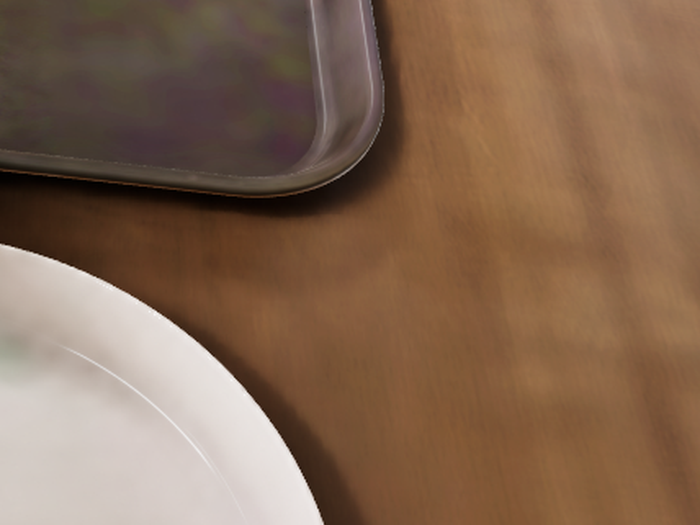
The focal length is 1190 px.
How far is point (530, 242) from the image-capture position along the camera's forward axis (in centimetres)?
36.9

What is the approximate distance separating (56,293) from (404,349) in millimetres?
99

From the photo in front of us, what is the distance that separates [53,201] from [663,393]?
181 millimetres

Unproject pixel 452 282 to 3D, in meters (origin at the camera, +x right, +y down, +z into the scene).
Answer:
(0.029, 0.006, 0.349)

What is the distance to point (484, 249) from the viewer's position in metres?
0.36

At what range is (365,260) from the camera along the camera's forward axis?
34.4 cm

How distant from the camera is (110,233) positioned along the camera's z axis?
1.051 feet

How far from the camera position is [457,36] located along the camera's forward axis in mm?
417

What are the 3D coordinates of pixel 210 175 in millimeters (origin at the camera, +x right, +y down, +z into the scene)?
(-38, -23, 320)

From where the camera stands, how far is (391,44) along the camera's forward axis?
40.4 centimetres

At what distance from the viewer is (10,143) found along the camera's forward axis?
32.4 cm

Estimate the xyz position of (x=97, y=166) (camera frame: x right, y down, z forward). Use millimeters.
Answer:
(-66, -25, 310)

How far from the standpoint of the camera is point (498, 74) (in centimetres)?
41.2

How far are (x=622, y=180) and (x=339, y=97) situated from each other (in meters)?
0.10

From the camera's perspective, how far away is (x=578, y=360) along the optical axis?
347 mm
